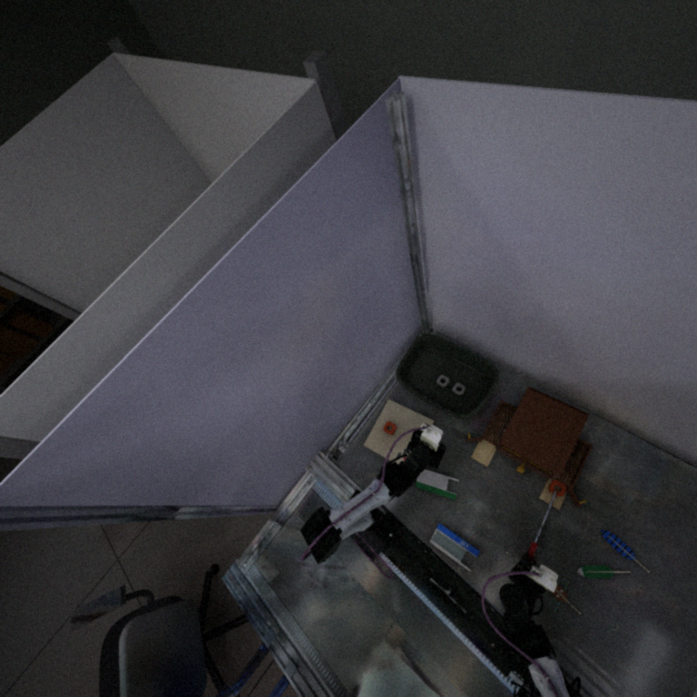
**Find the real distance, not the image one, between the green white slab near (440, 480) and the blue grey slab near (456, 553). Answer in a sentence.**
The Euclidean distance from the green white slab near (440, 480) to the blue grey slab near (456, 553) measures 21.9 cm.

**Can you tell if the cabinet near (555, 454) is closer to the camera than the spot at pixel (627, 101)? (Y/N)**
N

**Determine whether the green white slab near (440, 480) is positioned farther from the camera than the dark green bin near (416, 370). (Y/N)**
N

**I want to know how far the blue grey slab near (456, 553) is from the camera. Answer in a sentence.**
The blue grey slab near (456, 553) appears at a camera distance of 104.0 cm.

